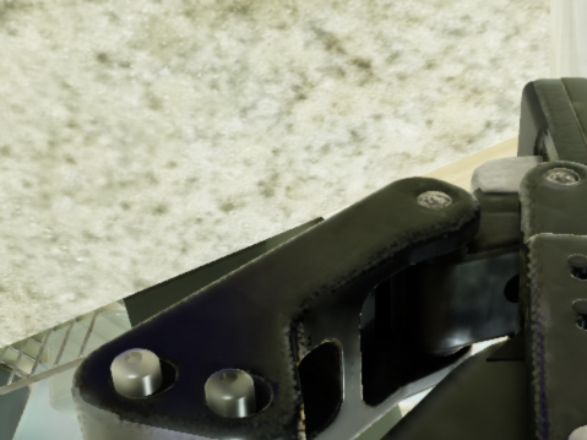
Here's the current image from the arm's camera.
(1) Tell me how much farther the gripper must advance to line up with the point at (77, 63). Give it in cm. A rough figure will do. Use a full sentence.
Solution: Along where the gripper points, the separation between its tips and the point at (77, 63) is 26 centimetres.
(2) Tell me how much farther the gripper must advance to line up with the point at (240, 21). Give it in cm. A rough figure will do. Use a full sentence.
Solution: Along where the gripper points, the separation between its tips and the point at (240, 21) is 25 centimetres.
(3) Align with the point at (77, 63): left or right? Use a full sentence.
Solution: To line up with the point at (77, 63), the gripper must shift left.
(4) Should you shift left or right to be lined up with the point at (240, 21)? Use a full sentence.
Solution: To bring the tool in line with the point at (240, 21), nudge it left.
